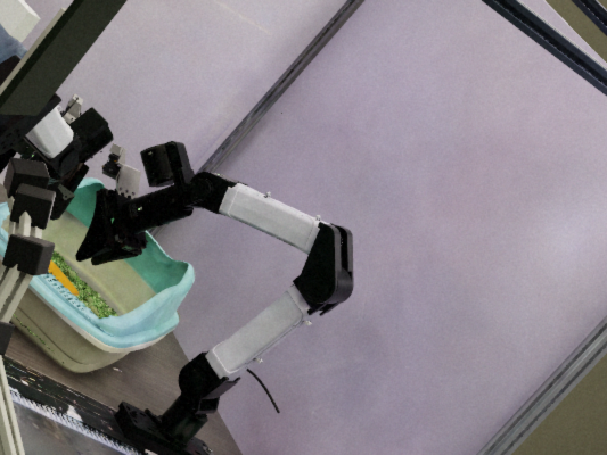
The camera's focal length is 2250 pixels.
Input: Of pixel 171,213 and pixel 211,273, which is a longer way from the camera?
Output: pixel 211,273
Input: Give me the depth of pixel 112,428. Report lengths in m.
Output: 3.59 m
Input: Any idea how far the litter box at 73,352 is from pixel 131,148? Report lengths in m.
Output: 0.78 m
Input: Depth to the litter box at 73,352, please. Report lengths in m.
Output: 3.63 m
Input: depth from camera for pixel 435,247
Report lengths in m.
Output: 3.91 m
